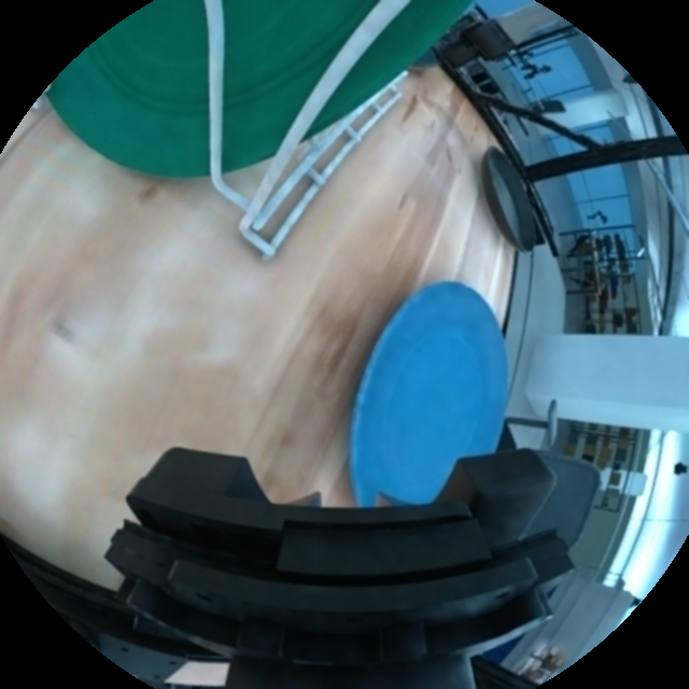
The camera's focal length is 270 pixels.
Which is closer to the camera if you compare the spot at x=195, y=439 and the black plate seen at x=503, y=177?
the spot at x=195, y=439
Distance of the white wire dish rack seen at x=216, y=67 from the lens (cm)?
~4.5 cm
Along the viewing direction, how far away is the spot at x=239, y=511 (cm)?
~3.3 cm
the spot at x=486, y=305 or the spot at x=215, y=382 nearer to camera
the spot at x=215, y=382
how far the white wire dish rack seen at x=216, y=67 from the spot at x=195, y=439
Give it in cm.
~17.7 cm
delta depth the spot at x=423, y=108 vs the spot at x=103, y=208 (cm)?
~16.1 cm
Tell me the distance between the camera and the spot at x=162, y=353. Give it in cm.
~12.8 cm
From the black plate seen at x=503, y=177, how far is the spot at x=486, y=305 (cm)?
~32.0 cm
